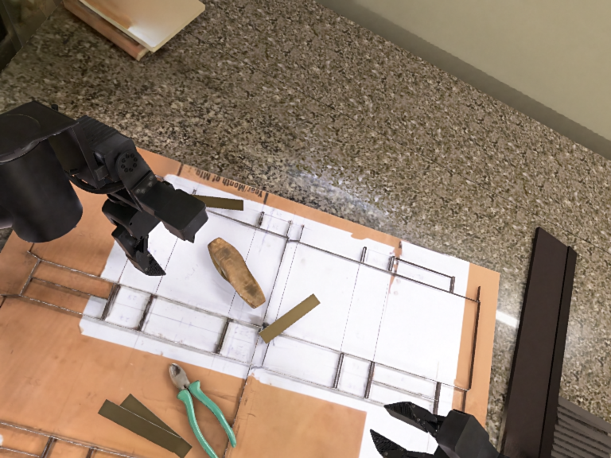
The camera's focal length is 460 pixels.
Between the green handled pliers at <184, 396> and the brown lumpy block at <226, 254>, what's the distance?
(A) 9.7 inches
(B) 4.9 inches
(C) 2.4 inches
(A) 9.7 inches
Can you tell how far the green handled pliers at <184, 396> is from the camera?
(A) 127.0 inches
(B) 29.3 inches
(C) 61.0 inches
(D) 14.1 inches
(B) 29.3 inches
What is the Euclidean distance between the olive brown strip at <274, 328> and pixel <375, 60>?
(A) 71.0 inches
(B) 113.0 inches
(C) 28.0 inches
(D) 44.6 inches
(C) 28.0 inches
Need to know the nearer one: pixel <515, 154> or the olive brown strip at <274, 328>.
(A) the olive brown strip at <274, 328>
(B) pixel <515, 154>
(A) the olive brown strip at <274, 328>
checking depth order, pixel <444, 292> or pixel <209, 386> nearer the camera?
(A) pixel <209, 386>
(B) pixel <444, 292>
(A) pixel <209, 386>
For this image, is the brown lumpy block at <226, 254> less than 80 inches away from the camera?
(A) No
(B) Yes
(B) Yes
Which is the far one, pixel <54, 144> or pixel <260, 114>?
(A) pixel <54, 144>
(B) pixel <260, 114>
(B) pixel <260, 114>
